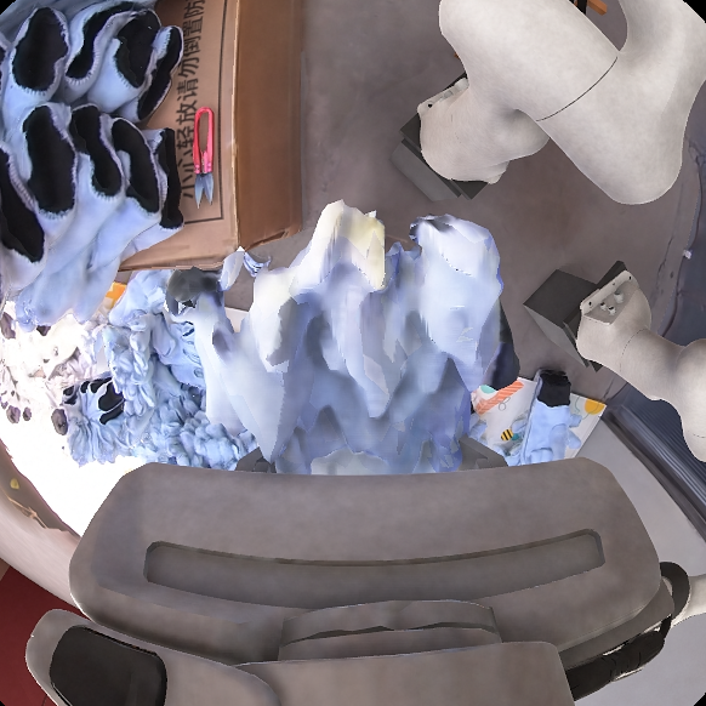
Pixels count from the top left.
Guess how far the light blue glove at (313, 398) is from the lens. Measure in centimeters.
about 12.9 cm
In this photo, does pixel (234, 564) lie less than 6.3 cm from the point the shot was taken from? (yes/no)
no
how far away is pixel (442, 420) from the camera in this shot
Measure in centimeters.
about 13.2 cm
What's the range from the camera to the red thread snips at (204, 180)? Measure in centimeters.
about 27.7 cm
